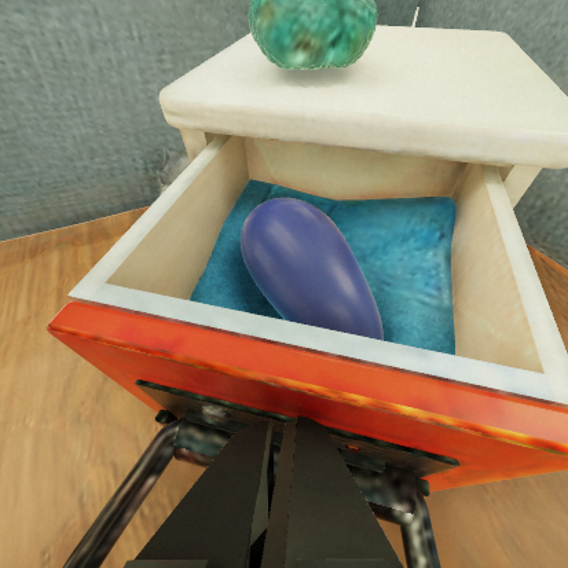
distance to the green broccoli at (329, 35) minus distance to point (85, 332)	4.0 centimetres
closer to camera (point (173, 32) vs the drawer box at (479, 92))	the drawer box at (479, 92)
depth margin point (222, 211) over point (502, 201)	3.9 centimetres
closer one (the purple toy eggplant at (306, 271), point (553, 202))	the purple toy eggplant at (306, 271)
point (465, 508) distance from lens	10.5 centimetres
